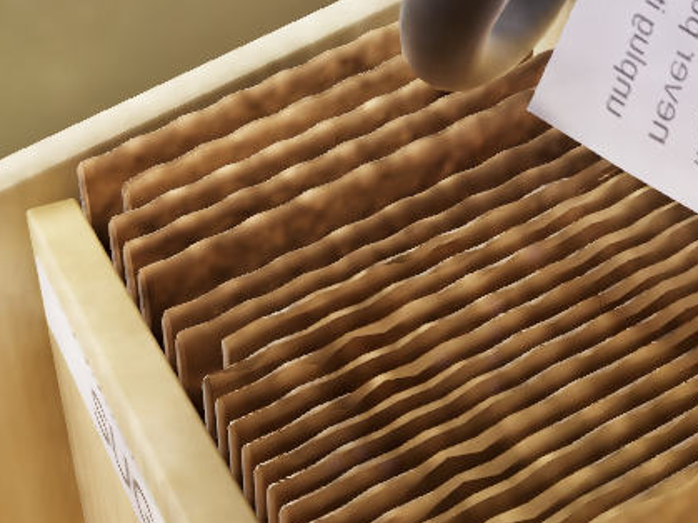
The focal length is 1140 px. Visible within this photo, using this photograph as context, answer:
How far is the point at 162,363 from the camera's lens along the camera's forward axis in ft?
0.435

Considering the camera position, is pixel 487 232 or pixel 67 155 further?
pixel 67 155

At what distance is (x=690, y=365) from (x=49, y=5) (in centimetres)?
13.0

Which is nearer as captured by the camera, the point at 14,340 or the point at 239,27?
the point at 14,340

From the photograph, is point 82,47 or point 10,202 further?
point 82,47

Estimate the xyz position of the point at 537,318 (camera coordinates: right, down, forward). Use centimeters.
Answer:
(2.0, 0.6, 12.1)

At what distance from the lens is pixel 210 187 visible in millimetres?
146

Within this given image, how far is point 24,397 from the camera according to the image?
175 mm

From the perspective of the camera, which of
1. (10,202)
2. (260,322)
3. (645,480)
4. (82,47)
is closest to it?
(645,480)

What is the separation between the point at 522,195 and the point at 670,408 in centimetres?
3.6

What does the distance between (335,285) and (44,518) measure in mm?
90

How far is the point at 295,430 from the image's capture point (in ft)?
0.377

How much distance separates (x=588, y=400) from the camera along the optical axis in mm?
112

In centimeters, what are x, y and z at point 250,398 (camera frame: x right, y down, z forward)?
(-1.0, 1.4, 11.9)

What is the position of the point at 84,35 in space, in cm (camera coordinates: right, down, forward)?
(-4.7, -4.0, 20.0)

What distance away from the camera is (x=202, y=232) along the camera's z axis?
0.465 ft

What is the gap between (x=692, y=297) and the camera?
0.384ft

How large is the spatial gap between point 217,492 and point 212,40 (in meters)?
0.113

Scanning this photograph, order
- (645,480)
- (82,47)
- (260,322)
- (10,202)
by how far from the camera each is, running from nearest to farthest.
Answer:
(645,480) → (260,322) → (10,202) → (82,47)

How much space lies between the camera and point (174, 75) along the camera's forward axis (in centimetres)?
21.1

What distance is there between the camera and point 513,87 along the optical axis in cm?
15.1

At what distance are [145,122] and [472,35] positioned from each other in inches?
2.88
